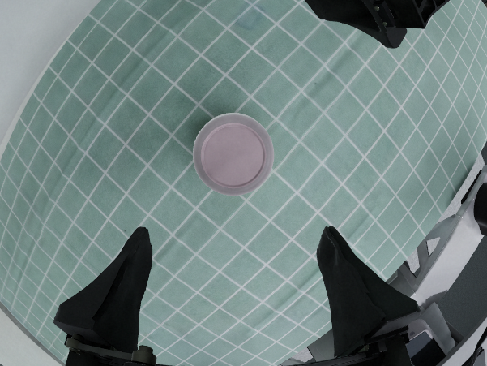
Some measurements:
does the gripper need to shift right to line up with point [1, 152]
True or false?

False

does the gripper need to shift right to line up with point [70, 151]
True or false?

False

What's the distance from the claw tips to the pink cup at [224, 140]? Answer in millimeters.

Around 67mm

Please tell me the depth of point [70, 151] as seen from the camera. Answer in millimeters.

Around 281mm

